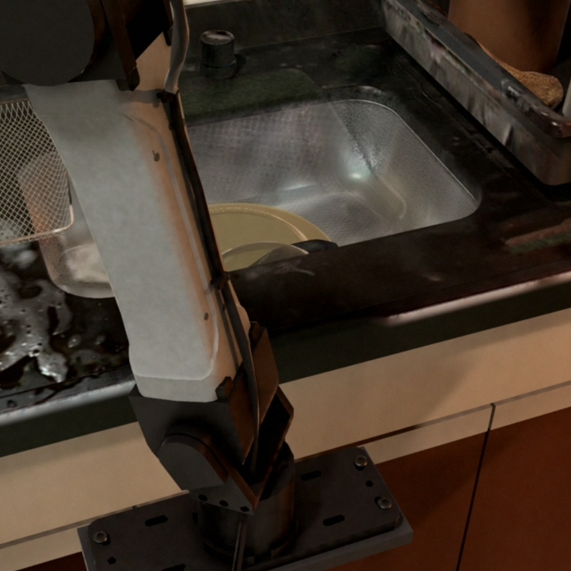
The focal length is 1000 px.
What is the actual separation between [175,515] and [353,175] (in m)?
0.623

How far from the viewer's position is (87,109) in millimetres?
451

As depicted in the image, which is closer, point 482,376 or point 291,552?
point 291,552

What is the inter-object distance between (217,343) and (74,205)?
0.601 metres

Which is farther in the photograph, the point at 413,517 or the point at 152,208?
the point at 413,517

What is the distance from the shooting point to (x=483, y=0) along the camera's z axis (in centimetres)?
104.7

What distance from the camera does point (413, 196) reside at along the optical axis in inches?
44.07

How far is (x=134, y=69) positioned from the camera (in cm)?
44.5

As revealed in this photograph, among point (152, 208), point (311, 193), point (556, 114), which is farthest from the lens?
point (311, 193)

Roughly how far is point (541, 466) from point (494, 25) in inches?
19.23

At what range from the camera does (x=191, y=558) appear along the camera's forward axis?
2.099 ft

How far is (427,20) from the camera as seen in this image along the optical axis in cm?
104.1

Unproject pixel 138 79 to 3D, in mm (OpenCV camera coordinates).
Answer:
(-66, -92, 448)

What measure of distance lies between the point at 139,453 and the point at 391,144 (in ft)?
1.583

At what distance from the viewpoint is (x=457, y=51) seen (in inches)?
39.25

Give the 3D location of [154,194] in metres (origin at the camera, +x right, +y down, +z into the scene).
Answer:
(-0.063, -0.044, 0.483)

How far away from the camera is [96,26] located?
0.412m
